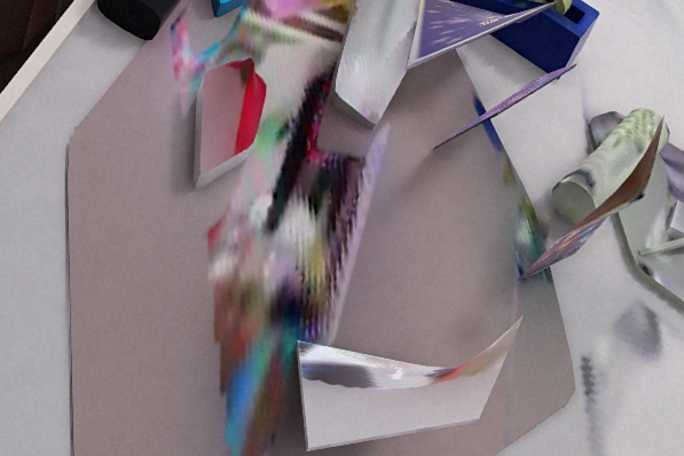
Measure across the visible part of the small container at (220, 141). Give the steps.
True size ≈ 6.1 cm
Edges: (195, 122), (258, 124)
Size in pixels = √((258 − 195)² + (124 − 122)²) = 63 px
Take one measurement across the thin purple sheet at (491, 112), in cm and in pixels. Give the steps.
True size ≈ 16.2 cm
Edges: (433, 149), (566, 66)
Size in pixels = √((566 − 433)² + (149 − 66)²) = 157 px
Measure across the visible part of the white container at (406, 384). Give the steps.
True size ≈ 17.2 cm
Edges: (301, 396), (498, 374)
Size in pixels = √((498 − 301)² + (396 − 374)²) = 198 px
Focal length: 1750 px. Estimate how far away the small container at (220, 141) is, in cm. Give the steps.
Depth = focal length × true size ÷ size in pixels = 1750 × 6.1 ÷ 63 = 169.4 cm
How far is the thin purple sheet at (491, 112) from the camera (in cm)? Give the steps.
Depth = focal length × true size ÷ size in pixels = 1750 × 16.2 ÷ 157 = 180.6 cm
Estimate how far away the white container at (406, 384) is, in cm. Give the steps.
Depth = focal length × true size ÷ size in pixels = 1750 × 17.2 ÷ 198 = 152.0 cm
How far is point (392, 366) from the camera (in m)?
1.584
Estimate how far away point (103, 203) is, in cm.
163.7
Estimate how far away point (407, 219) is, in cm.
172.3
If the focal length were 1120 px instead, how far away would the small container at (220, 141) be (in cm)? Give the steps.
Depth = focal length × true size ÷ size in pixels = 1120 × 6.1 ÷ 63 = 108.4 cm
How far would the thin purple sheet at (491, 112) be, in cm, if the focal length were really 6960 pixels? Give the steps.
Depth = focal length × true size ÷ size in pixels = 6960 × 16.2 ÷ 157 = 718.2 cm
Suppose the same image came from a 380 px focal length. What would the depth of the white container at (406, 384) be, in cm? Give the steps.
Depth = focal length × true size ÷ size in pixels = 380 × 17.2 ÷ 198 = 33.0 cm
